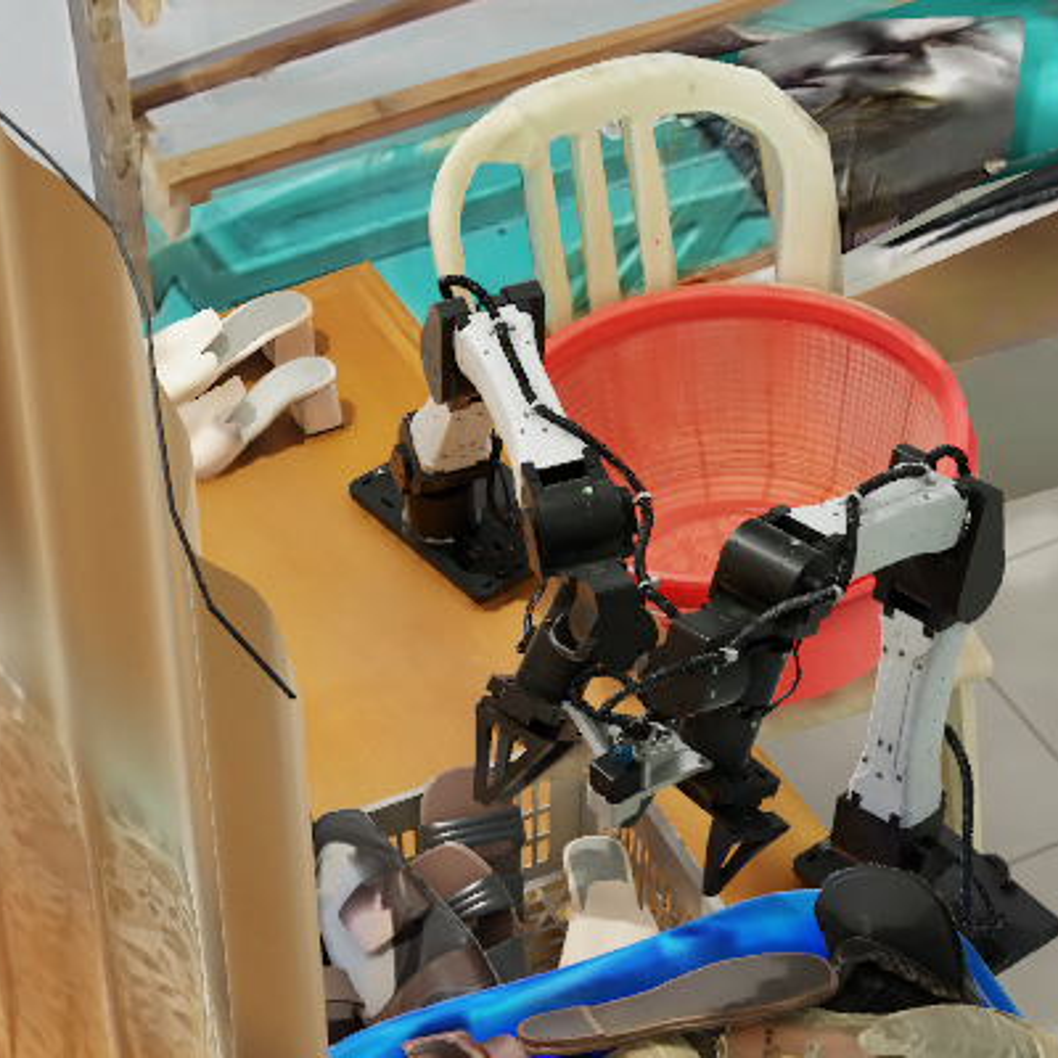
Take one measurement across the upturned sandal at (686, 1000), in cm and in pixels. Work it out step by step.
True span ≈ 24.5 cm
Opposite edges: (518, 1032), (835, 972)
Apparent span = √((835 - 518)² + (1032 - 972)²) = 323 px
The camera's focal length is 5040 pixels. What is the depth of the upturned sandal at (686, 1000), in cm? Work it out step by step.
Depth = focal length × true span / apparent span = 5040 × 24.5 / 323 = 382.3 cm
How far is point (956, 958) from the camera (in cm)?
385.0
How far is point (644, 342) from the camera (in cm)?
499.3
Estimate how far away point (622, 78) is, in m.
4.89
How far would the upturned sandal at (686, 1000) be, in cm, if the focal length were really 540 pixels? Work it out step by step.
Depth = focal length × true span / apparent span = 540 × 24.5 / 323 = 41.0 cm
